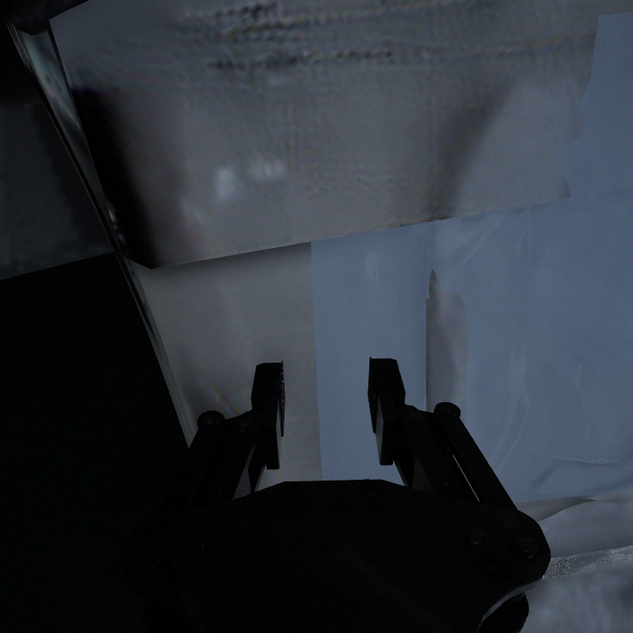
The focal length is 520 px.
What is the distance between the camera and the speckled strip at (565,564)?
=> 26.1 centimeters
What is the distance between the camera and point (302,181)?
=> 18.2 centimeters
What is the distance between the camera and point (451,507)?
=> 11.9 centimeters
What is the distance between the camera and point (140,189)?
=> 18.2 centimeters
